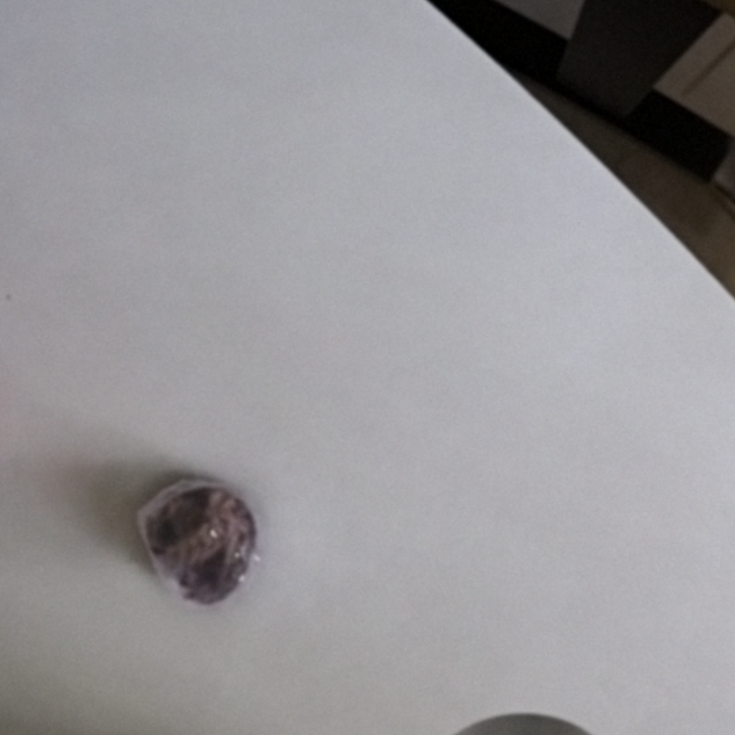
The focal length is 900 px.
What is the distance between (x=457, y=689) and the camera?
1.666 ft

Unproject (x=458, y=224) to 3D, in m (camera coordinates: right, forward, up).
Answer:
(0.048, 0.476, 0.076)

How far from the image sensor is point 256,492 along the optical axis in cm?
50.9

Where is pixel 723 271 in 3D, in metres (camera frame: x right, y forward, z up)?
(0.488, 1.171, 0.139)

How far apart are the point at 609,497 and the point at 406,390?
0.418 feet

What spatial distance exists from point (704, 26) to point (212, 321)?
1.246ft

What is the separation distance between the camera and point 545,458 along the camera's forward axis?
484 mm

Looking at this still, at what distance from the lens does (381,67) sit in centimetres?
47.1

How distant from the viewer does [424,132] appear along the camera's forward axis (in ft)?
1.549

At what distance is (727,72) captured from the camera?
1.137 metres

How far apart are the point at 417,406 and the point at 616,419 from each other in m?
0.109

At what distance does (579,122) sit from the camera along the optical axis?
3.854 feet

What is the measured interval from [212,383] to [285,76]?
175mm

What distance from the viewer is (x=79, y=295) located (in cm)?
50.9

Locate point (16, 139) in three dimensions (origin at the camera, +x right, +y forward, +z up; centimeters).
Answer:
(-21.2, 50.3, 13.7)

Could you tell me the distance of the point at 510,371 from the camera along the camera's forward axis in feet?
1.579
